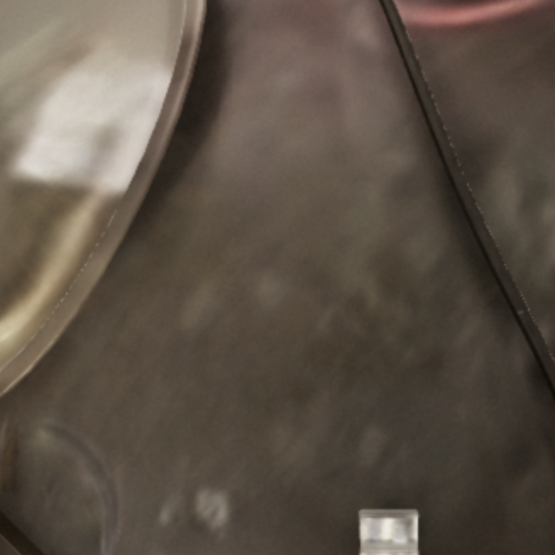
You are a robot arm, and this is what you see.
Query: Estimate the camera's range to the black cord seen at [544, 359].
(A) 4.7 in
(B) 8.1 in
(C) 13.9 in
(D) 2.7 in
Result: A
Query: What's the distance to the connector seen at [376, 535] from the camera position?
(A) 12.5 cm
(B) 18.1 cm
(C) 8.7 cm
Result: A
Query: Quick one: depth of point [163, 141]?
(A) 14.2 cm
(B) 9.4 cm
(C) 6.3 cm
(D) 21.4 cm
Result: A
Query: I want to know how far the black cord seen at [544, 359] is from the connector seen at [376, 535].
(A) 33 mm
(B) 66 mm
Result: B
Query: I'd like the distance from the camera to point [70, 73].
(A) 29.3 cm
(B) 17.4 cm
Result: B
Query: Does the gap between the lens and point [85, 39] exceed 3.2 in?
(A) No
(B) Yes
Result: B
